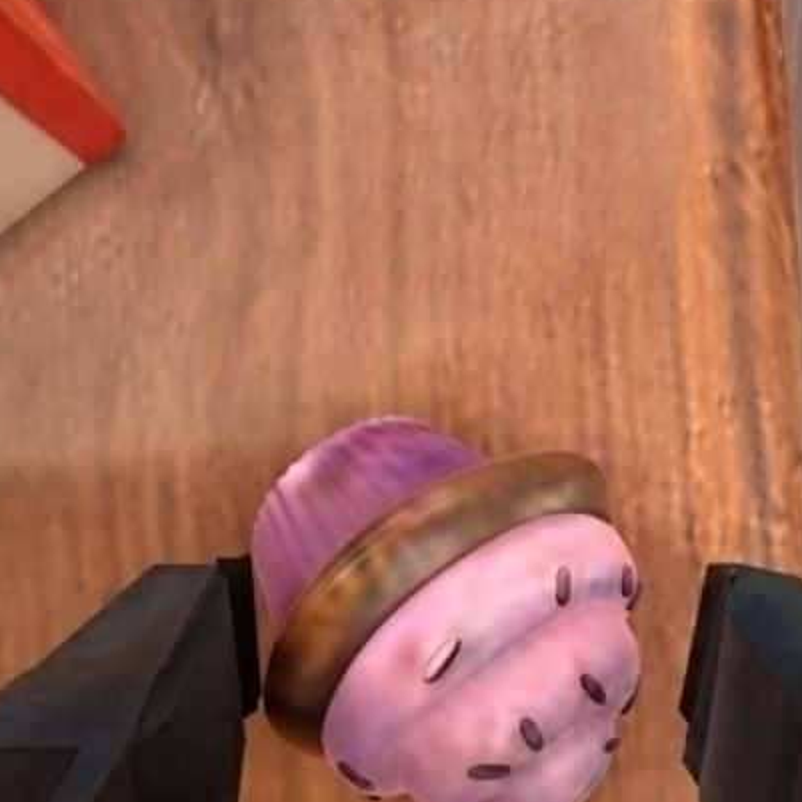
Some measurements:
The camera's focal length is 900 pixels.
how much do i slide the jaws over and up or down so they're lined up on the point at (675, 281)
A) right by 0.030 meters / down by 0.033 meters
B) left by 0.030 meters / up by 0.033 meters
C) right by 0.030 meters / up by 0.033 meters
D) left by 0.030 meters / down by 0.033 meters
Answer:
C
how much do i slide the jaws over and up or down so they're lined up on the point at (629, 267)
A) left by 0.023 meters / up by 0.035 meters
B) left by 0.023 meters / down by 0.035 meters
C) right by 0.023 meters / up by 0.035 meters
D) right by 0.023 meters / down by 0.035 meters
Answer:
C
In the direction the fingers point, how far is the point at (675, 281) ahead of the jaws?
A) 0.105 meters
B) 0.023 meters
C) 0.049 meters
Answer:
C
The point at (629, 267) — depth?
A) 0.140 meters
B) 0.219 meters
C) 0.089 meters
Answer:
A
